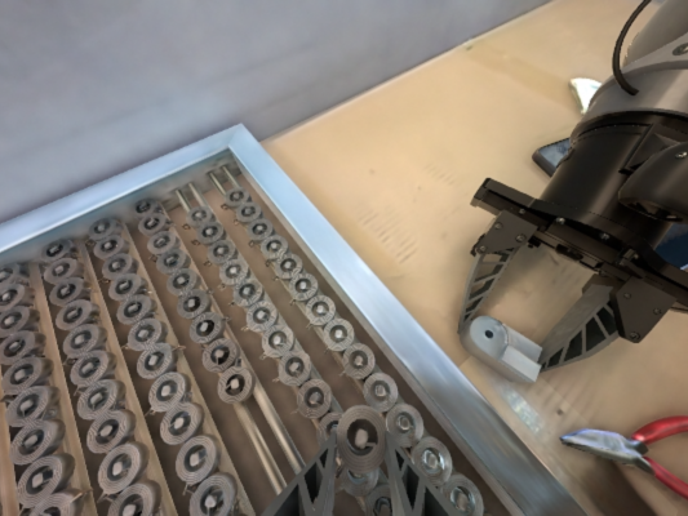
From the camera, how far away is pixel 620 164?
0.130 meters

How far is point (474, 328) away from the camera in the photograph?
0.171 m

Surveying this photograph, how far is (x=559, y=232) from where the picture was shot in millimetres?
148

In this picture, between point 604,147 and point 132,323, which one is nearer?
point 604,147

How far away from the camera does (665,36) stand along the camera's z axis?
0.146 meters

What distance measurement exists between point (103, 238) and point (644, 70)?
0.383 meters

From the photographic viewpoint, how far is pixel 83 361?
0.169 metres

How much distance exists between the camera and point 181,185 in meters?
0.242

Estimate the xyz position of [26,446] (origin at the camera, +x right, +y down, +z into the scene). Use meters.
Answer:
(-0.176, 0.105, 0.149)

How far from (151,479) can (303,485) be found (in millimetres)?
134

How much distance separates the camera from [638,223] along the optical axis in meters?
0.124

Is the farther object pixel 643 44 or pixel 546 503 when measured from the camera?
pixel 643 44

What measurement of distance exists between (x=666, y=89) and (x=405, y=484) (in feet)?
0.737

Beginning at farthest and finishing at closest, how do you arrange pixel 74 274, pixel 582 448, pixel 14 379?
pixel 74 274, pixel 14 379, pixel 582 448

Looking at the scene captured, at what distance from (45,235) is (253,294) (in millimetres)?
169

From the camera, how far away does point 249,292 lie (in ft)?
0.608

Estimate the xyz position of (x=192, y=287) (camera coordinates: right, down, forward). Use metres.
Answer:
(-0.110, 0.021, 0.190)
